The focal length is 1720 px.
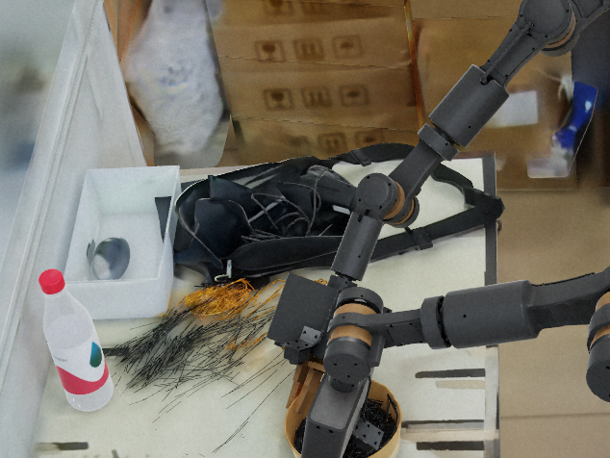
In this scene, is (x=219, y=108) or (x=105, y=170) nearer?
(x=105, y=170)

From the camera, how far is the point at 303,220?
2.412 metres

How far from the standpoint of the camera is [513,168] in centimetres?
348.6

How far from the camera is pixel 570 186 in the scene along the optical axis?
3495mm

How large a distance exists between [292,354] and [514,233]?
142.0cm

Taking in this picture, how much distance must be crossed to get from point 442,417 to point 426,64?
4.336 feet

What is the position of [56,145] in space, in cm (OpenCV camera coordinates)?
(-34.6, -11.6, 238.7)

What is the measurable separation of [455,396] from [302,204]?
0.421m

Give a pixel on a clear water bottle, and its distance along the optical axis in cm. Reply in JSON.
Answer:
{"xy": [92, 389], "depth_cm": 219.6}

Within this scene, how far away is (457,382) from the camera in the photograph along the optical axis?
7.141 feet

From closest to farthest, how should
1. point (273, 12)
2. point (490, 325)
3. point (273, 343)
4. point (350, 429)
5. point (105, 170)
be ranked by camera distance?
point (490, 325) → point (350, 429) → point (273, 343) → point (105, 170) → point (273, 12)

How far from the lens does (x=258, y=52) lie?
11.380 feet

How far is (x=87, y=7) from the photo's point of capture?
2.592 m

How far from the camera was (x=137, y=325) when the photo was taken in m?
2.334

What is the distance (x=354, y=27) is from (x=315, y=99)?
8.61 inches

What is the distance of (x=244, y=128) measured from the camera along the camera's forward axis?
3626 mm

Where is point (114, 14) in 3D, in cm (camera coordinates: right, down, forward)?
(-39.3, -44.1, 353.6)

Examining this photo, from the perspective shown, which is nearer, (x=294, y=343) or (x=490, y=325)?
(x=490, y=325)
